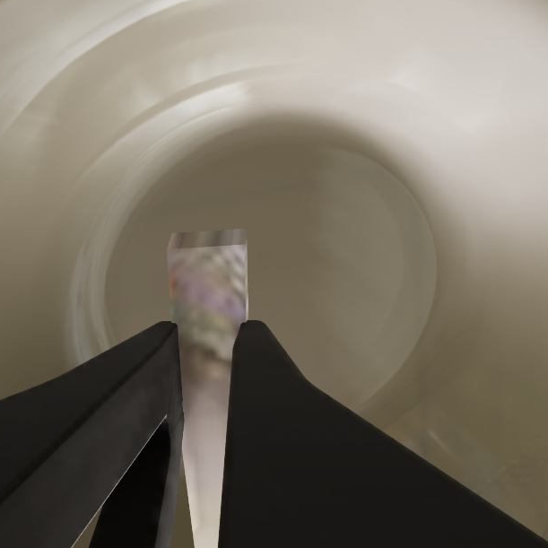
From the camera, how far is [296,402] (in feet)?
0.23

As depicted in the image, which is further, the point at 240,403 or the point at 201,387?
the point at 201,387

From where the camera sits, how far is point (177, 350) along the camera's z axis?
0.351 feet

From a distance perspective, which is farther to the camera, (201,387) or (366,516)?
(201,387)

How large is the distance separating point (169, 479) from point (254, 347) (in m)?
0.02

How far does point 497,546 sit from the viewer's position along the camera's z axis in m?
0.04

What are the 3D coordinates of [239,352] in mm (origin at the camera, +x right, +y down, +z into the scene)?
(-4, 9, 88)

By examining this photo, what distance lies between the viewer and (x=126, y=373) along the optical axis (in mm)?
79

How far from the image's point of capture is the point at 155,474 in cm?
9.8

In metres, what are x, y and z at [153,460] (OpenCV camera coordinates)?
(-0.015, 0.023, 0.100)

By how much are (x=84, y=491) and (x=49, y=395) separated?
1.0 cm

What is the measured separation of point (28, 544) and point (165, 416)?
4.4cm

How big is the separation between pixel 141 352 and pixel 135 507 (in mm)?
20

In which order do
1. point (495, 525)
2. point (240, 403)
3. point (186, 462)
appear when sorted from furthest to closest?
1. point (186, 462)
2. point (240, 403)
3. point (495, 525)

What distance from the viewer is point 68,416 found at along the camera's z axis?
6.5 cm

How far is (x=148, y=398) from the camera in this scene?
8.8cm

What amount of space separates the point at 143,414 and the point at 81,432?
0.02 metres

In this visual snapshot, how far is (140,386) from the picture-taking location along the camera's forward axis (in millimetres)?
84

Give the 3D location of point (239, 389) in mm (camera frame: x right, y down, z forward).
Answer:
(-3, 10, 73)

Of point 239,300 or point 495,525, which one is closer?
point 495,525

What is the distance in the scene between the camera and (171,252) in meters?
0.10

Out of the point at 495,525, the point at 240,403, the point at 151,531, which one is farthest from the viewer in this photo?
the point at 151,531
